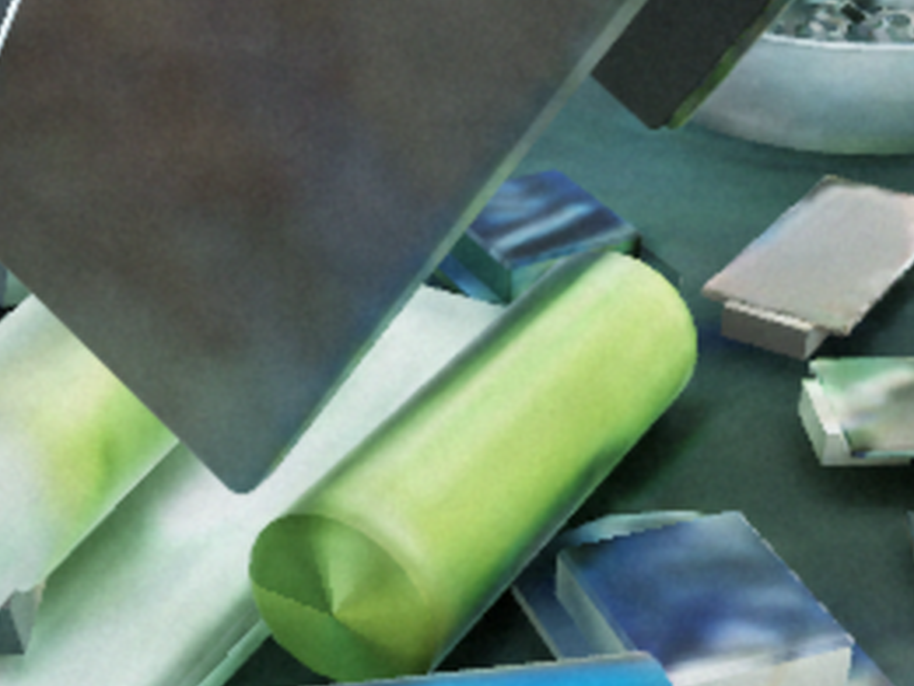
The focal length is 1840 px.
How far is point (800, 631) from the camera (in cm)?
13.7
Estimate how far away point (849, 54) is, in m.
0.209
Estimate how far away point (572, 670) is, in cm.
11.8
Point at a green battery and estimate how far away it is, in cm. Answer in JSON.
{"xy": [551, 407], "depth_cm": 15.1}
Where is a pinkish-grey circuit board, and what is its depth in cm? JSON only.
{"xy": [800, 292], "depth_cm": 18.3}
